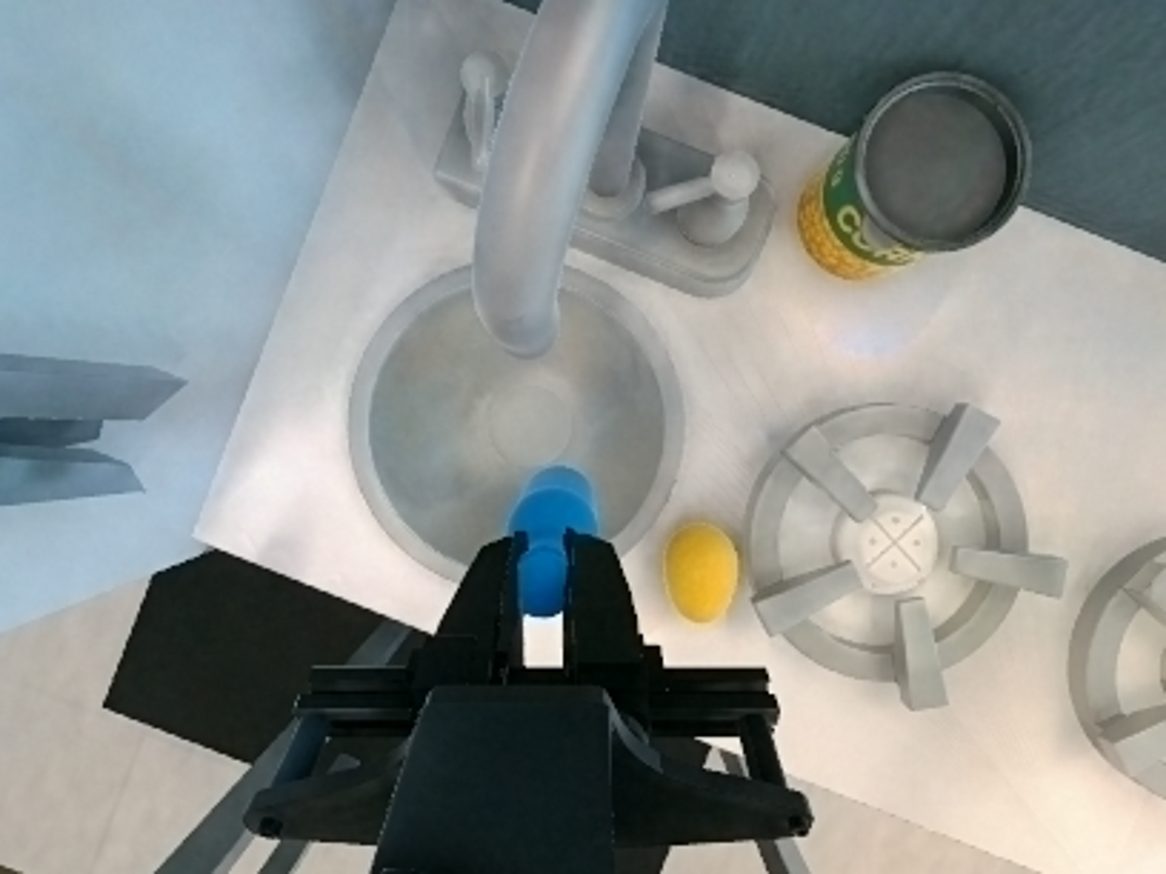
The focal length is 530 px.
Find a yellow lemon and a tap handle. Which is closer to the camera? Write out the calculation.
Yellow lemon: pixel (695, 561), depth ≈ 22.0 cm
Tap handle: pixel (730, 187), depth ≈ 19.1 cm
Comparison: 19.1 < 22.0
Closer: tap handle
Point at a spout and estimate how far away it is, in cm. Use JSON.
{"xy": [601, 104], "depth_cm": 9.1}
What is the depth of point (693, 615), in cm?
22.7
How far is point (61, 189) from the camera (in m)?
0.141
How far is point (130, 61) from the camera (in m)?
0.145
